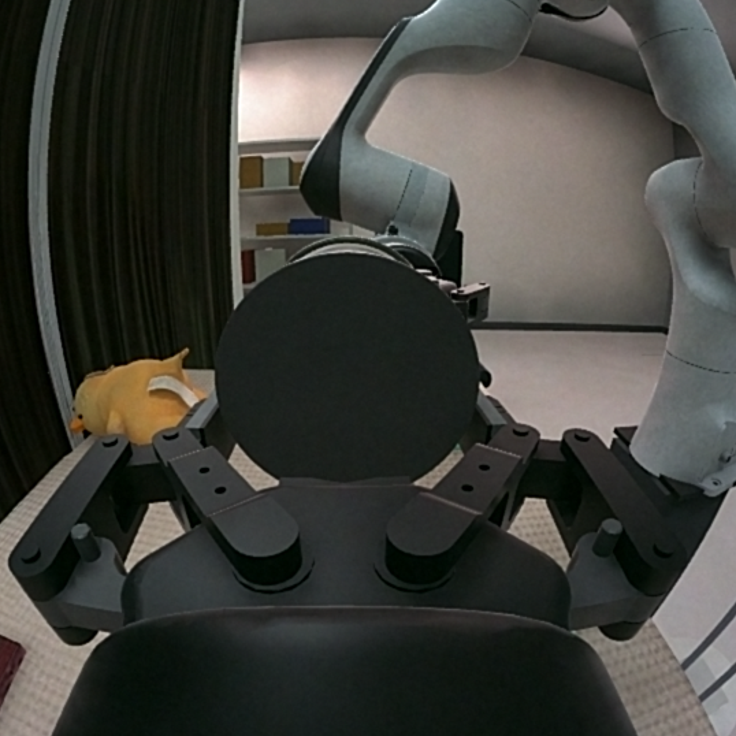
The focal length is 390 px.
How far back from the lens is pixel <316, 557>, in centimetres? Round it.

6

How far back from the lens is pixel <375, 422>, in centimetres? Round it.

12

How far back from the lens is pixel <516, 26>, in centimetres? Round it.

27

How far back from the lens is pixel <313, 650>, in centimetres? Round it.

2

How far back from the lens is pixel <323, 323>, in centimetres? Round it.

11

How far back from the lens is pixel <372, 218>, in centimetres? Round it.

39

